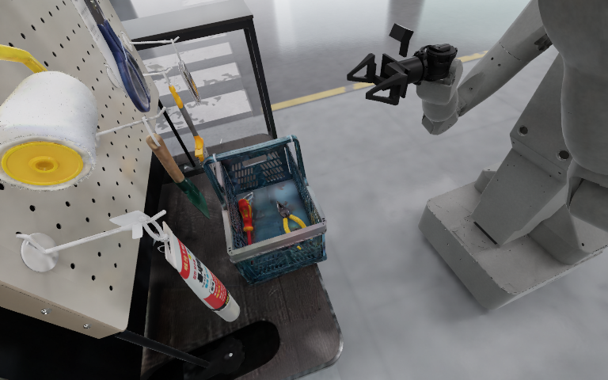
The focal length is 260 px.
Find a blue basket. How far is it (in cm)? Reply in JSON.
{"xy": [267, 235], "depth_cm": 68.0}
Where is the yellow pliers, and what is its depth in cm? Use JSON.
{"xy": [284, 210], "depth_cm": 71.1}
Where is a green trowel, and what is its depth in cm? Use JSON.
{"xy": [157, 146], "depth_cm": 36.8}
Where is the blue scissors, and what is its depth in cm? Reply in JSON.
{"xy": [120, 67], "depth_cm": 28.5}
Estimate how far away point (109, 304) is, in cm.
29.1
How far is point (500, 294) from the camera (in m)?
1.009
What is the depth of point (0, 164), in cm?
12.9
